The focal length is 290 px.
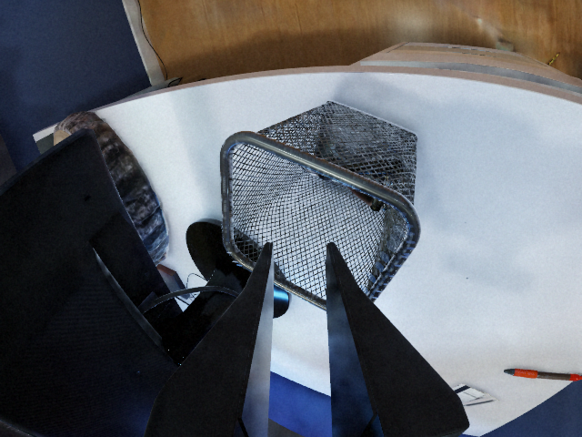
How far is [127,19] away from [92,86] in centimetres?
40.3

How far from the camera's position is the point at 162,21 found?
3.363 ft

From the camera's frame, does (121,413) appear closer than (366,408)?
No

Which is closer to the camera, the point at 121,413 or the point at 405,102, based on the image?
the point at 405,102

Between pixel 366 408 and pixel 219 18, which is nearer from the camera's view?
pixel 366 408

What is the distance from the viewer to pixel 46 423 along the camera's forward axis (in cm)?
14.8

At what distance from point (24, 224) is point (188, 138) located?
0.20 meters

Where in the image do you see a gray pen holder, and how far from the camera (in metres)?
[394, 259], 0.118 metres

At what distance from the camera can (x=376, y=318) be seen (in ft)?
0.24

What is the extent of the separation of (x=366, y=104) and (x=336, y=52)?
0.79 m

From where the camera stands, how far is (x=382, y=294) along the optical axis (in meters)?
0.31

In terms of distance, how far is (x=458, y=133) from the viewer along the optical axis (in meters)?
0.17

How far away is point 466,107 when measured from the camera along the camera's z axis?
15.3 cm

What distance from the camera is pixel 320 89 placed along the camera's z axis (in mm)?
199

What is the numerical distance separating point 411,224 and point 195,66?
1.31 metres

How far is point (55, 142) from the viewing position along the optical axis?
42.3 centimetres

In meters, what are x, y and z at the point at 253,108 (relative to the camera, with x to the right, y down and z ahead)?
(-0.034, -0.097, 0.239)

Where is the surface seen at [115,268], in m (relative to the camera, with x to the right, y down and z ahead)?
(-0.182, 0.051, 0.253)
